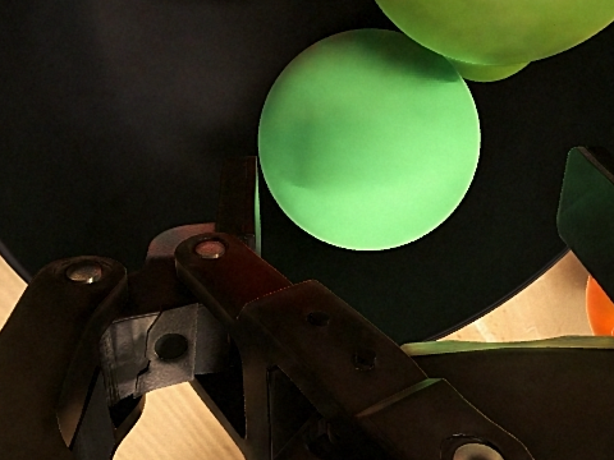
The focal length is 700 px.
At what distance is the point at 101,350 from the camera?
0.103 meters

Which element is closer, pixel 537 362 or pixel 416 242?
pixel 537 362

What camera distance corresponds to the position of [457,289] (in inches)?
8.06

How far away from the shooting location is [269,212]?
0.219 m

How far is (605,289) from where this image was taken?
0.462 feet

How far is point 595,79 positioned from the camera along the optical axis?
7.62 inches

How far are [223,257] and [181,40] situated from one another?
0.340ft

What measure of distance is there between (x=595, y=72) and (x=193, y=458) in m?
0.215

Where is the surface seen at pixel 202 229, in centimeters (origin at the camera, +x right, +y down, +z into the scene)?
(-1.9, 0.0, 12.6)

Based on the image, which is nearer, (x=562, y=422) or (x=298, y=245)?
(x=562, y=422)

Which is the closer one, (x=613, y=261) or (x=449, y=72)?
(x=613, y=261)

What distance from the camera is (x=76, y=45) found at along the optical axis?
176 mm

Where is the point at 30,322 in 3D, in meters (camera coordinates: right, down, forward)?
(-0.037, 0.012, 0.093)

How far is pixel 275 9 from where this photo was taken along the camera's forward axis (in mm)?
196

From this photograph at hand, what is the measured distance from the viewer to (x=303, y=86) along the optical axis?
17.2 cm

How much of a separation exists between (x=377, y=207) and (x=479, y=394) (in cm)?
8.9

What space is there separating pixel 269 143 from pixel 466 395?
10.7cm
